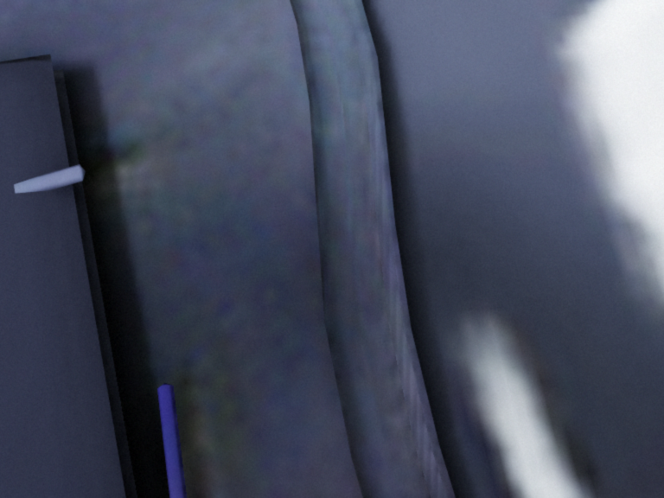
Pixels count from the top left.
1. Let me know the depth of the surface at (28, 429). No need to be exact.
about 0.11 meters
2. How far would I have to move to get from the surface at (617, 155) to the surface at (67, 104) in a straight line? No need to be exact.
about 0.09 meters
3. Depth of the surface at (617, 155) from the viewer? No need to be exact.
about 0.14 meters
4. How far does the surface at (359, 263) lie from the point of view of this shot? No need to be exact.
about 0.13 meters
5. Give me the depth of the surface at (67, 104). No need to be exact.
about 0.13 meters
